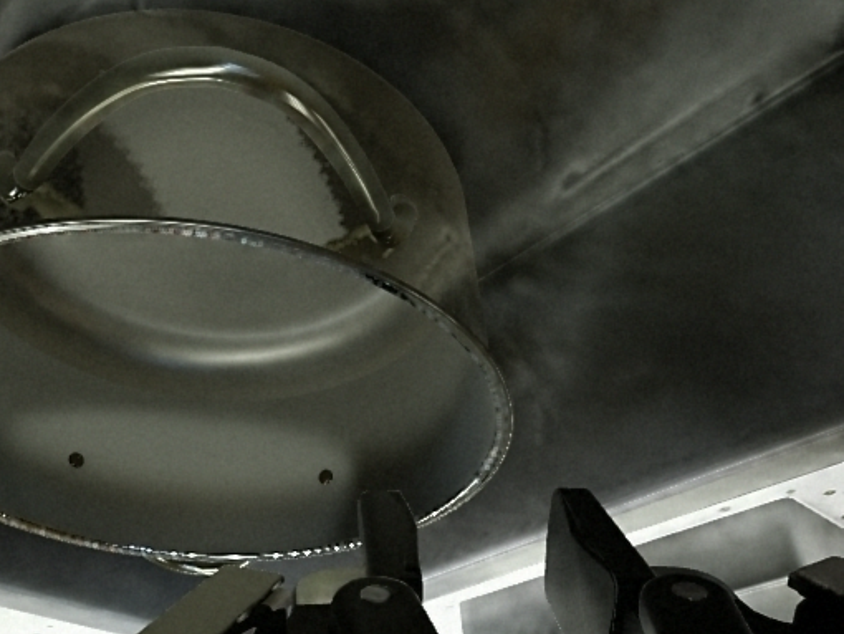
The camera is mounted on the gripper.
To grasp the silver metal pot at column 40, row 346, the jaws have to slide left.
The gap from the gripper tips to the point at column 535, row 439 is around 4.9 cm.
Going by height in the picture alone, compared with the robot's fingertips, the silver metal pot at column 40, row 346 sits higher.
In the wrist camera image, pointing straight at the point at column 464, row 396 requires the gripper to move up.
